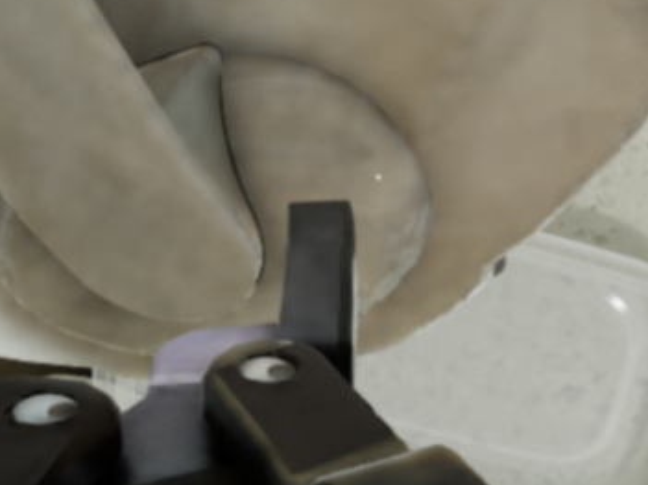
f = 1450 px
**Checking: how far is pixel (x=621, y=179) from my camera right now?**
50.4 cm

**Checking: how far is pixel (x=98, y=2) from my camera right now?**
25.2 cm

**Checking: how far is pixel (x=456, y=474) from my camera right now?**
10.1 cm

